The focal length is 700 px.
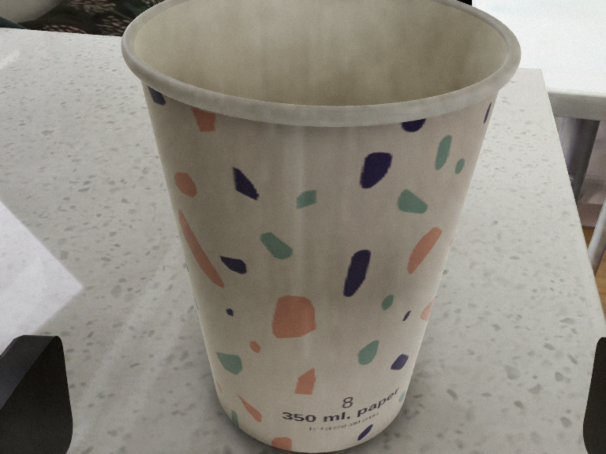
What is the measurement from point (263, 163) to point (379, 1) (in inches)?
3.24

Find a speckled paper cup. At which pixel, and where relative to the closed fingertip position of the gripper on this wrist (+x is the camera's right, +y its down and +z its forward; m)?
(362,189), offset (0.009, -0.029, 0.005)

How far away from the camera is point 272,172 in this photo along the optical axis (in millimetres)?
136

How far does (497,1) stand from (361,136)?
3.808 feet

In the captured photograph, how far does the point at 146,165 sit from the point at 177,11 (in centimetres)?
16.4

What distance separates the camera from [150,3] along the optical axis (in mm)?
1093

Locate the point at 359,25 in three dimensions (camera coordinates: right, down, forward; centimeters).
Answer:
(1.6, -5.7, 19.9)

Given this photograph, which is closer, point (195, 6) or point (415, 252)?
point (415, 252)

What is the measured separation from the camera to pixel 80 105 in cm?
39.1

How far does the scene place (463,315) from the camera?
0.809ft

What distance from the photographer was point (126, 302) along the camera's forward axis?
9.86 inches

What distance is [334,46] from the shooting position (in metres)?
0.203

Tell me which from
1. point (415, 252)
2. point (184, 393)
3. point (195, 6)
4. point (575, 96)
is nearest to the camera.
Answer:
point (415, 252)

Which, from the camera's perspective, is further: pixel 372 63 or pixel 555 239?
pixel 555 239

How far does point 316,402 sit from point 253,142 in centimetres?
7.9

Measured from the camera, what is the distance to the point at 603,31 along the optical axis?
106.0 cm

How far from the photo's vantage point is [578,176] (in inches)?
50.50

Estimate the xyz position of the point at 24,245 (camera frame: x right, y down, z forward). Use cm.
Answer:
(-11.1, 0.7, 27.9)
